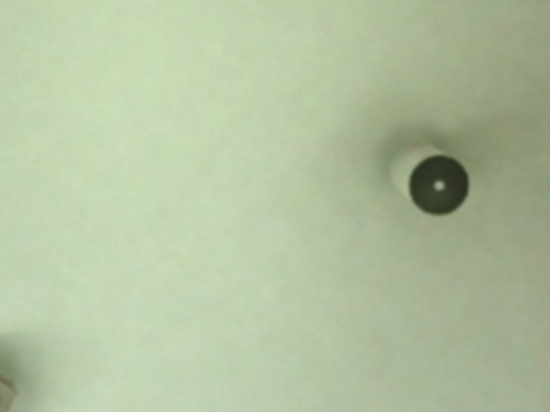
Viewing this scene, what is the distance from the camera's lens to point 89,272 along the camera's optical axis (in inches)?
8.32

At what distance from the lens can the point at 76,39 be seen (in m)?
0.21

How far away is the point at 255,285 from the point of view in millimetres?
213

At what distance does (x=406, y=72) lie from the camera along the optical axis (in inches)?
8.27

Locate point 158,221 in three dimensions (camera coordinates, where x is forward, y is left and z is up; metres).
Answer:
(0.211, 0.016, -0.002)

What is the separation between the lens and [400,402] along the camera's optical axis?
216 mm

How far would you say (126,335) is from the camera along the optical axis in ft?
0.70

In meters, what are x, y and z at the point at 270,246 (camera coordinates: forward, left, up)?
(0.212, 0.001, -0.006)

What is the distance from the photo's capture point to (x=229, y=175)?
0.21 metres

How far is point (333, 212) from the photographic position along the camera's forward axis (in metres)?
0.21

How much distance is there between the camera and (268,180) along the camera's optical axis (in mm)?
211

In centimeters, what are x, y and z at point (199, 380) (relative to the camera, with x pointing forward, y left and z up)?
(21.4, 1.1, -2.5)

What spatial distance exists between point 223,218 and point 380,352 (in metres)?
0.03
